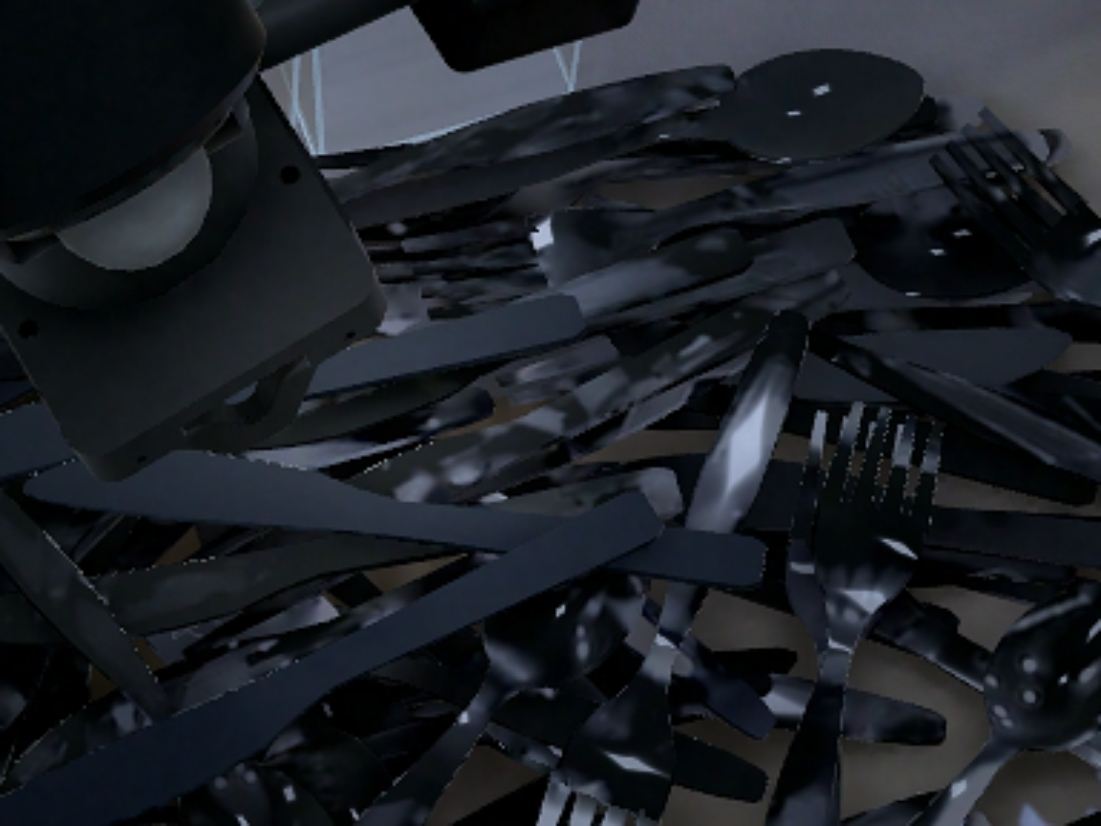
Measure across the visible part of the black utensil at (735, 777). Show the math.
Physical span ≈ 2.2 cm
Edges: (677, 758), (767, 788)
Apparent span = √((767 − 677)² + (788 − 758)²) = 95 px
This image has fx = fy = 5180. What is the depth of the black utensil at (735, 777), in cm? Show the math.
Depth = focal length × physical span ÷ apparent span = 5180 × 2.2 ÷ 95 = 120.0 cm
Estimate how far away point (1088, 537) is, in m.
1.226
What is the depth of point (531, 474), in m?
1.212
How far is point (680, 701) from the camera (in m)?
1.203
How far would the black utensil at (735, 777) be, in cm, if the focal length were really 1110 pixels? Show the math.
Depth = focal length × physical span ÷ apparent span = 1110 × 2.2 ÷ 95 = 25.7 cm
